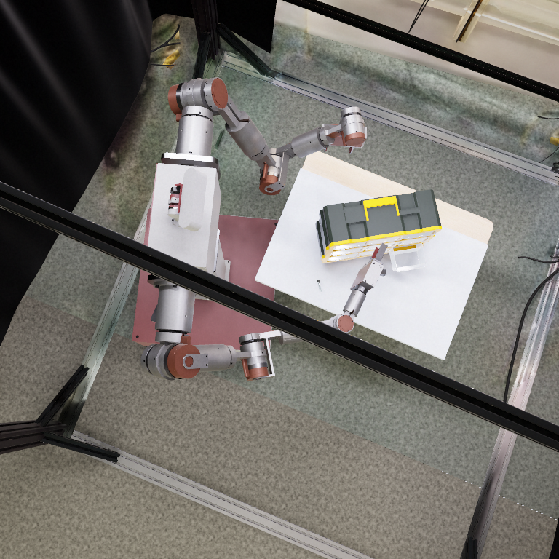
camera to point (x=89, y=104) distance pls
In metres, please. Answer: About 2.84 m
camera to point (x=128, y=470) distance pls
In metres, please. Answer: About 2.98 m
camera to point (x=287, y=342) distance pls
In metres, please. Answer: About 2.21 m
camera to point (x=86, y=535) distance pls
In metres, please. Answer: About 2.94 m
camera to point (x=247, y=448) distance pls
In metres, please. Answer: About 3.03 m
